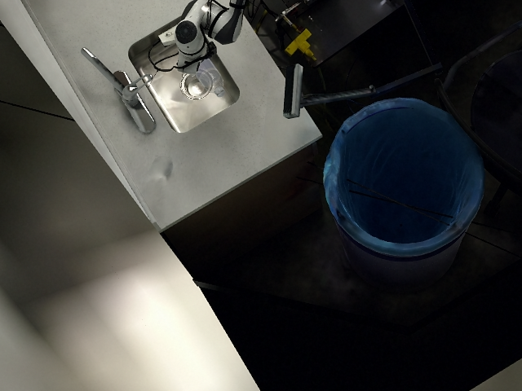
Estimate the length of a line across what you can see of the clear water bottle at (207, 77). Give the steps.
True span: about 7.1 cm
Edges: (200, 83), (218, 70)
Apparent span = sqrt((218 - 200)^2 + (83 - 70)^2) = 22 px
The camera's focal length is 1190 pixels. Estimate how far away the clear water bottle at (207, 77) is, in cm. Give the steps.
Distance = focal length * true span / apparent span = 1190 * 7.1 / 22 = 384.0 cm
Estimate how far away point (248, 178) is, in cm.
392.9
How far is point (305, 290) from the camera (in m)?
4.68
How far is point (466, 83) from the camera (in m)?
4.85
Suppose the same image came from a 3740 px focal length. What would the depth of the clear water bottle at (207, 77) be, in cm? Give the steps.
Distance = focal length * true span / apparent span = 3740 * 7.1 / 22 = 1207.0 cm
